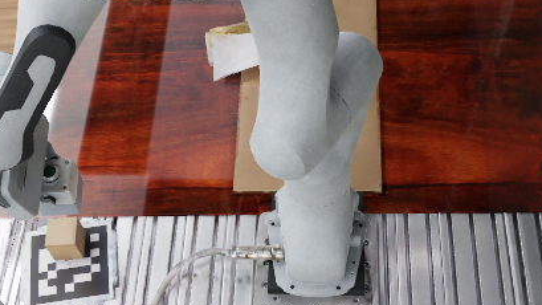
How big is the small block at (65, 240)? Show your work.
Physical size ≈ 8.0 cm
Opposite edges: (64, 217), (66, 259)
Size in pixels = √((66 − 64)² + (259 − 217)²) = 42 px
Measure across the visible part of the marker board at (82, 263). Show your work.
Physical size ≈ 18.6 cm
Opposite edges: (21, 273), (117, 258)
Size in pixels = √((117 − 21)² + (273 − 258)²) = 97 px
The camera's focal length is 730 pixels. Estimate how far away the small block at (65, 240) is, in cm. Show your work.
Distance = focal length × physical size ÷ size in pixels = 730 × 8.0 ÷ 42 = 139.0 cm
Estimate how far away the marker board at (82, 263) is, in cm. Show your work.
Distance = focal length × physical size ÷ size in pixels = 730 × 18.6 ÷ 97 = 140.0 cm
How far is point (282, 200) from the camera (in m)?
1.273
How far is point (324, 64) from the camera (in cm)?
94.6
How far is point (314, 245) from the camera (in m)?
1.237
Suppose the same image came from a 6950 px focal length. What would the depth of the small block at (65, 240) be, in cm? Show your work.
Distance = focal length × physical size ÷ size in pixels = 6950 × 8.0 ÷ 42 = 1323.8 cm
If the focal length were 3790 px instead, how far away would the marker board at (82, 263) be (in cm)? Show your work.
Distance = focal length × physical size ÷ size in pixels = 3790 × 18.6 ÷ 97 = 726.7 cm
